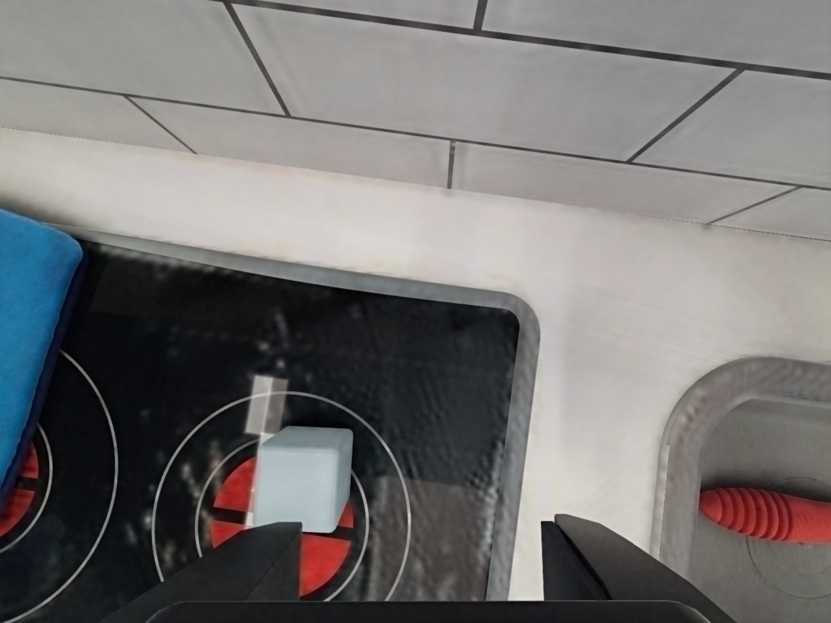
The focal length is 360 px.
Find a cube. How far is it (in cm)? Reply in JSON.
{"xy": [315, 474], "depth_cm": 10.5}
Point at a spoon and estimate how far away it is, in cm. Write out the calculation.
Location: (812, 525)
Endpoints: (762, 538), (769, 491)
Apparent span = sqrt((769 - 762)**2 + (538 - 491)**2) = 48 px
Real span ~ 2.3 cm
Distance = focal length * real span / apparent span = 360 * 2.3 / 48 = 17.2 cm
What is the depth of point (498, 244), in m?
0.14
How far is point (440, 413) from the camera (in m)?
0.13
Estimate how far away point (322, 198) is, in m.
0.14
